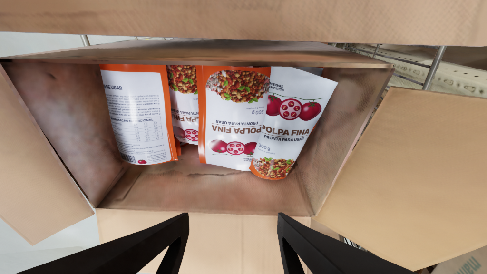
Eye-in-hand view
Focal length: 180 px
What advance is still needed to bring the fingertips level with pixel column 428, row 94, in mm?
27 mm

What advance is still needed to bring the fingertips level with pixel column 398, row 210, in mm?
50 mm

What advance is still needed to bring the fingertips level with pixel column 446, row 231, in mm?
29 mm

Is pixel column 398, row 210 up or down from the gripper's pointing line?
down

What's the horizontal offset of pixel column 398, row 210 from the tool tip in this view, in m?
right: 0.150 m

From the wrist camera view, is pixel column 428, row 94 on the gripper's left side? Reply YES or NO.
NO

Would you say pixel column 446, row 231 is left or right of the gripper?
right

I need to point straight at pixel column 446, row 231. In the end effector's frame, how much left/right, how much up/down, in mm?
right: 172 mm / down: 29 mm

